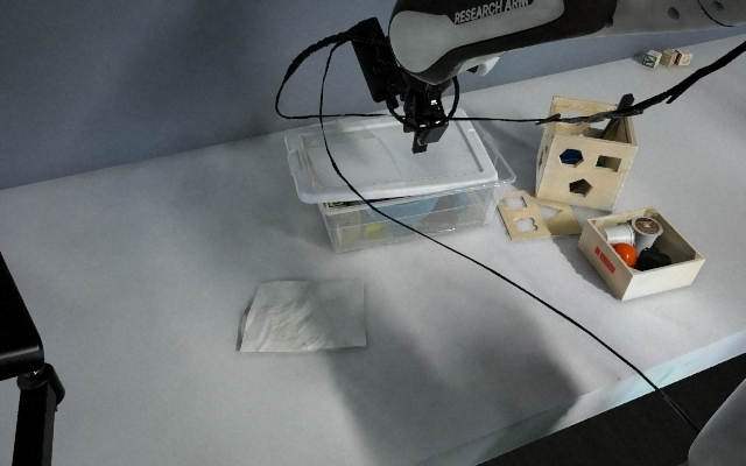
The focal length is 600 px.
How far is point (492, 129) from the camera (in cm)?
129.1
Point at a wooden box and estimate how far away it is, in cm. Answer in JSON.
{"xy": [630, 286], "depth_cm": 92.3}
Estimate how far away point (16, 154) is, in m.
1.082
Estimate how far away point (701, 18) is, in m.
0.440
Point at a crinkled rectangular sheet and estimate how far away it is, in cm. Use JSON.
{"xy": [295, 304], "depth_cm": 92.2}
